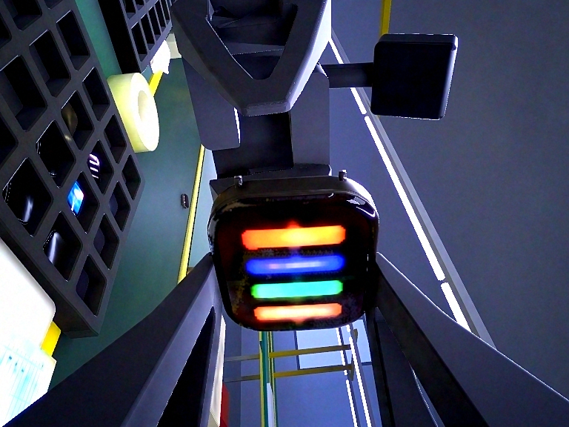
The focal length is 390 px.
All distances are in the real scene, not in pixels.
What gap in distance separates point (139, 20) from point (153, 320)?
902 millimetres

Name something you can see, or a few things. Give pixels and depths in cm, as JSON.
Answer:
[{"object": "black watch", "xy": [313, 255], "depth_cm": 9.3}]

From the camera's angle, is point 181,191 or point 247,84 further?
point 181,191

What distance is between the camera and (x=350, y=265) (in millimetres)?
95

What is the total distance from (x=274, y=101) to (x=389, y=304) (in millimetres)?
68

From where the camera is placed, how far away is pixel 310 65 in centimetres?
14.0

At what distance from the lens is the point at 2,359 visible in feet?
1.159

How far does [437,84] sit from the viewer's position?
208mm

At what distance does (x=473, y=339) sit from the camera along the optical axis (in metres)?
0.066

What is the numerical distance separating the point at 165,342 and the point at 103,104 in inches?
25.36

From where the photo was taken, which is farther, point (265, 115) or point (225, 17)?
point (265, 115)

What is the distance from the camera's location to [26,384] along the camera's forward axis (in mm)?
381

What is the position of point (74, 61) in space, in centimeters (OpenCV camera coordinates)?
(-29.7, -21.4, 54.8)

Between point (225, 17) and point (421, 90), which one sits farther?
point (421, 90)

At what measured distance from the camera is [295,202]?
85 mm

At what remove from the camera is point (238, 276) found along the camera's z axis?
0.097m

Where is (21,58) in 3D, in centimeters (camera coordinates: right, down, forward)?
(-28.2, -16.6, 41.5)

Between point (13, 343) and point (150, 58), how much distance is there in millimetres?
679
